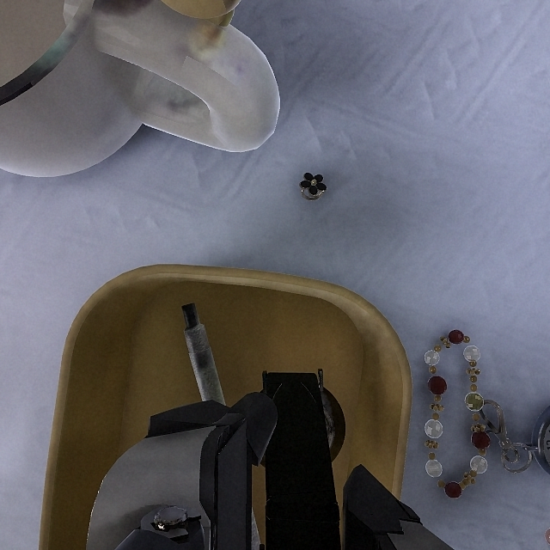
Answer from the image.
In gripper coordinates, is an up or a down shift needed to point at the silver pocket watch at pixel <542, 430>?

down

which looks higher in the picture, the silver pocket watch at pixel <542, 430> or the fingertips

the silver pocket watch at pixel <542, 430>

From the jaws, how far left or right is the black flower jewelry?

right 1.0 cm

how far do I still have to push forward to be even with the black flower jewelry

8.4 cm

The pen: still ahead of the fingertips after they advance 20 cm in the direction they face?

no

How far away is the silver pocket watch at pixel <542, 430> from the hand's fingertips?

14.4 cm

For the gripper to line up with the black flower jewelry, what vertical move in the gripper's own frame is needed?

up 9.1 cm

